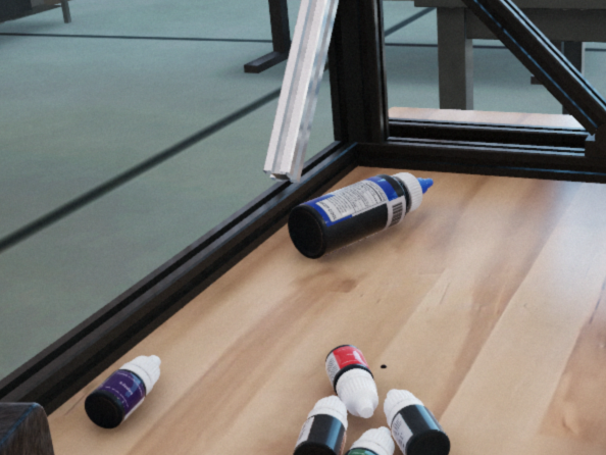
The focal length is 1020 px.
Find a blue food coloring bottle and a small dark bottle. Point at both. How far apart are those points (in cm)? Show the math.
Blue food coloring bottle: at (326, 229), depth ≈ 61.7 cm
Small dark bottle: at (414, 431), depth ≈ 41.8 cm
Offset in the image plane ≈ 11.2 cm
Depth offset = 61.7 − 41.8 = 19.9 cm
Straight-line distance = √(offset in the image plane² + depth offset²) = √(11.2² + 19.9²) = 22.8 cm
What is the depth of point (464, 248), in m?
0.64
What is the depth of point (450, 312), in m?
0.56
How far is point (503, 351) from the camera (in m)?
0.52
